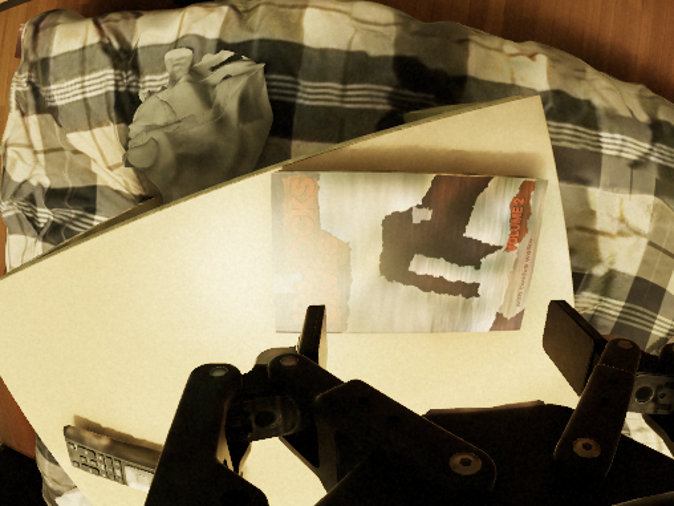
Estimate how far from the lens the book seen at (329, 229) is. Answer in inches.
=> The book seen at (329, 229) sits about 10.2in away.
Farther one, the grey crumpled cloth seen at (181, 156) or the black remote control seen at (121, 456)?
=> I think the grey crumpled cloth.
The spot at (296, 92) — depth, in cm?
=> 63.9cm, roughly.
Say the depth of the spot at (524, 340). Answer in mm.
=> Roughly 311mm.
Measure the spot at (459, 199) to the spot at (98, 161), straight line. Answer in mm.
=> Somewhere around 687mm.
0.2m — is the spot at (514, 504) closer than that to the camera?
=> Yes
